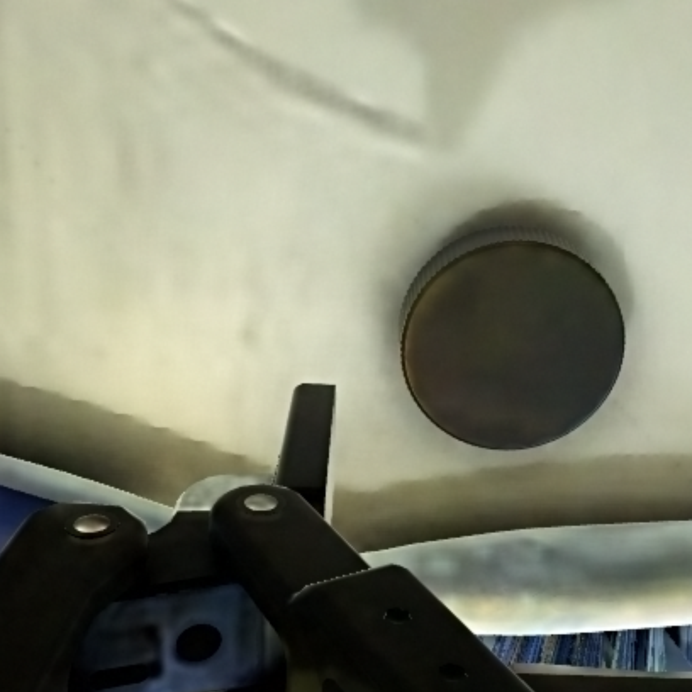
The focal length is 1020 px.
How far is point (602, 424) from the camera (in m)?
0.251
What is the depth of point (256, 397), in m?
0.244
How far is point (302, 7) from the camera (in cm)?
21.0
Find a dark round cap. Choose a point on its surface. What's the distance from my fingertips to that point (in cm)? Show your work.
Where the fingertips would meet: at (539, 432), depth: about 17.2 cm
Dark round cap: at (501, 334), depth: about 22.7 cm
Ahead = object depth - fingertip depth = 22.7 - 17.2 = 5.5 cm
Right of the fingertips: about -0.1 cm
Down from the fingertips: about -1.8 cm
Straight-line distance = sqrt(ahead^2 + right^2 + down^2) = sqrt(5.5^2 + (-0.1)^2 + (-1.8)^2) = 5.8 cm
